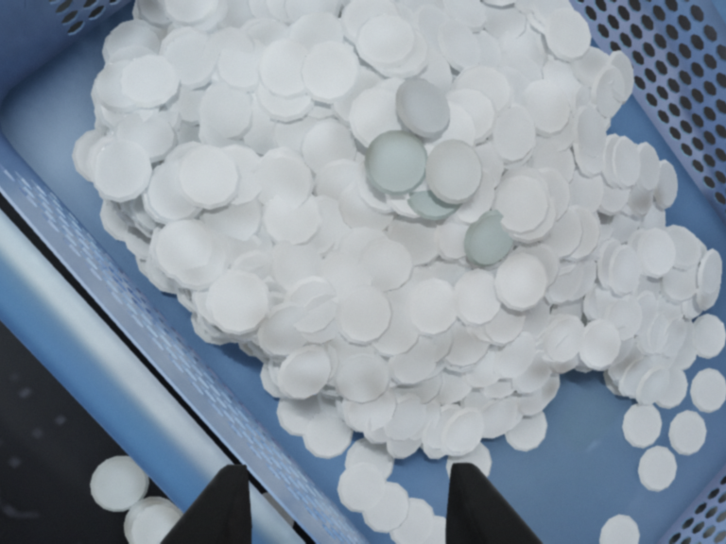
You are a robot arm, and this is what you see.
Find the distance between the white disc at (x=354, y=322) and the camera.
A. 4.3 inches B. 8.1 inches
B
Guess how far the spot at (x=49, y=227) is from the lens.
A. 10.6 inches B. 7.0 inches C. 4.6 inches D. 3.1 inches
B
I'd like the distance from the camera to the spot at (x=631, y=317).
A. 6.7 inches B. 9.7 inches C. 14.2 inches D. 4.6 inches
B
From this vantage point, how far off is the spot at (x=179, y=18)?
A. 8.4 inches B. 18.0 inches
A
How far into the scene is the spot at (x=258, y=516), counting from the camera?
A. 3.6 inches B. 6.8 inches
B
